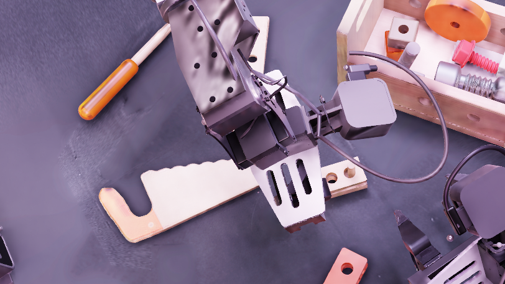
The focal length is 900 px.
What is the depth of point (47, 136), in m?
1.02
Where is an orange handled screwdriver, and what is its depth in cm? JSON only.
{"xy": [94, 109], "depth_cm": 101.4}
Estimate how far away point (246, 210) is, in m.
0.96
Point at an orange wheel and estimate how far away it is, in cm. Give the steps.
Pixel: (451, 9)
Opposite edges: (426, 6), (488, 31)
Span in the image = sqrt((488 - 426)^2 + (31 - 6)^2) = 67 px
Physical span: about 7.1 cm
Distance from the camera = focal length * physical span / span in the image = 900 * 7.1 / 67 = 95.4 cm
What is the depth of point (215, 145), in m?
1.00
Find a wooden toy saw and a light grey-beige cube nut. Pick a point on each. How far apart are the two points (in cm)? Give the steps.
Wooden toy saw: at (176, 195), depth: about 97.0 cm
Light grey-beige cube nut: at (404, 33), depth: about 97.4 cm
Gap across the image: about 30.1 cm
Depth gap = 97.4 - 97.0 = 0.4 cm
Total distance = sqrt(gap across the image^2 + depth gap^2) = sqrt(30.1^2 + 0.4^2) = 30.1 cm
